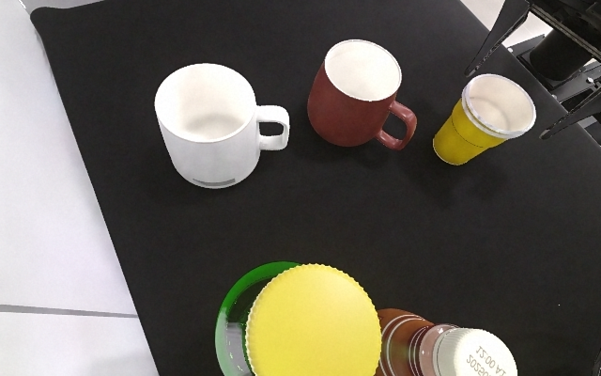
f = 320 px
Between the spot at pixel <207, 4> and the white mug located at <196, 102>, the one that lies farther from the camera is the spot at pixel <207, 4>.
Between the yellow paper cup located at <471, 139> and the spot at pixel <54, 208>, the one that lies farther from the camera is the yellow paper cup located at <471, 139>.
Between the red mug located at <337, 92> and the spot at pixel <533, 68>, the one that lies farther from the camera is the spot at pixel <533, 68>.
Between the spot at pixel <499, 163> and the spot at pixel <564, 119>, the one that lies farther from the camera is the spot at pixel <499, 163>.
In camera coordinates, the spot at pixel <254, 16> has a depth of 44cm.
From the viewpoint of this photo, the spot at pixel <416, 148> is 39cm away.
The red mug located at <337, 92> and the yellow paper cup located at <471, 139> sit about 15cm from each other.
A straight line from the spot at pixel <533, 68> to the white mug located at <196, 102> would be 53cm long.
